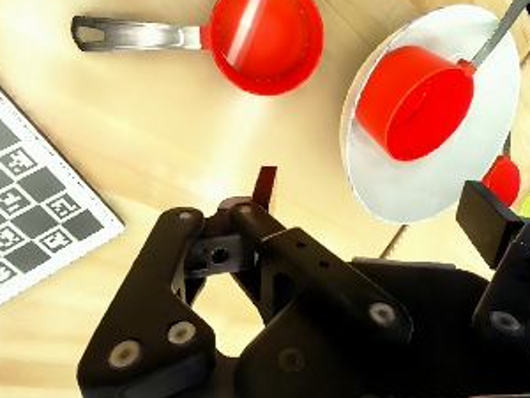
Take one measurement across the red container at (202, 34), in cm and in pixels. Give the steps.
True span ~ 15.7 cm
Opposite edges: (71, 34), (322, 34)
Apparent span = 322 - 71 = 251 px
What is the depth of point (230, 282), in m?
0.327
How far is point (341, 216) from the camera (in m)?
0.359
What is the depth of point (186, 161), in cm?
26.3
